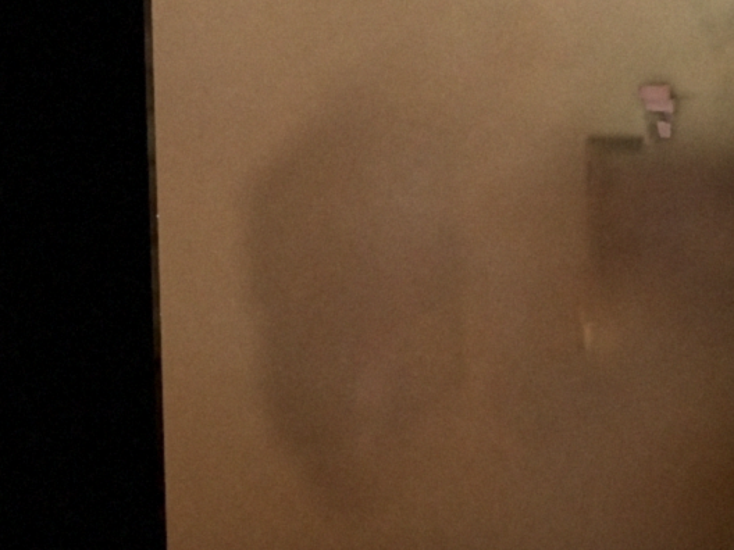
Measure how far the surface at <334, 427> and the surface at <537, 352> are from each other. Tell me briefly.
Roughly 0.28m in a straight line.
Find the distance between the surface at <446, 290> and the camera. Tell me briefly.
It's roughly 2.02m from the lens.
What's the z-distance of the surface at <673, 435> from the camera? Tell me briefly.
2.08m or so.
